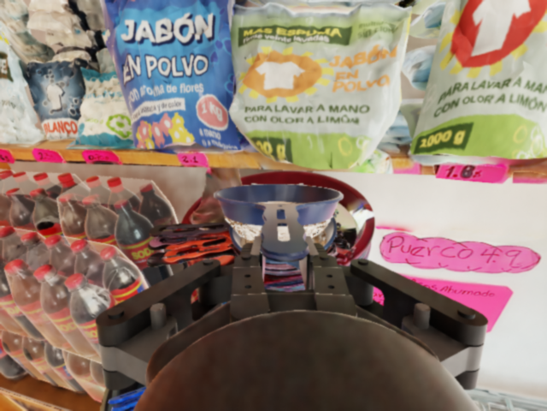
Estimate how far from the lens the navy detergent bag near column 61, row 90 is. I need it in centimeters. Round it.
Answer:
44 cm
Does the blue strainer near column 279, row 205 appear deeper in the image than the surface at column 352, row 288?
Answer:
yes
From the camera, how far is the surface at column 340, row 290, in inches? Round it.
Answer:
4 in
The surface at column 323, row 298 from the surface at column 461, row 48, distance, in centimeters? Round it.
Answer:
27 cm
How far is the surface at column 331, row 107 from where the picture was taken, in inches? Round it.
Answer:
10 in
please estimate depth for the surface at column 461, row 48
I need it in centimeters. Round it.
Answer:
24 cm
